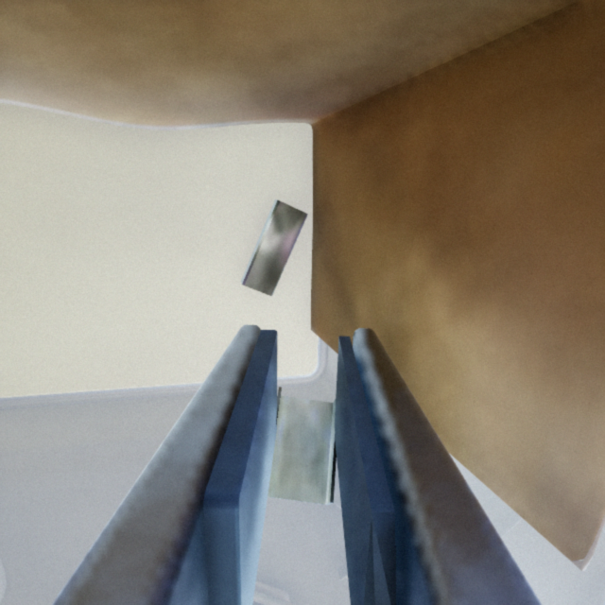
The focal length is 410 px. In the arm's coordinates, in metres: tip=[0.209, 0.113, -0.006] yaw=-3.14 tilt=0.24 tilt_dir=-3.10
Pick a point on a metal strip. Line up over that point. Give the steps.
Metal strip: pixel (281, 241)
Where the gripper would land: (257, 286)
Gap right in the image ≈ 0.009 m
Gap up in the image ≈ 0.017 m
Image right, in the arm's axes = (cos(yaw), sin(yaw)) = (cos(-3.14), sin(-3.14)) = (-1.000, -0.002)
Image up, in the arm's axes = (-sin(yaw), cos(yaw)) = (0.002, -1.000)
Move = gap right × image right + gap up × image up = 0.009 × (-1.000, -0.002) + 0.017 × (0.002, -1.000) = (-0.009, -0.017) m
Goal = tip + move = (0.209, 0.113) + (-0.009, -0.017) = (0.200, 0.096) m
Length of the move = √((-0.009)² + (-0.017)²) = 0.019 m
Lined up before moving (within 0.02 m)? 0.019 < 0.02, so yes
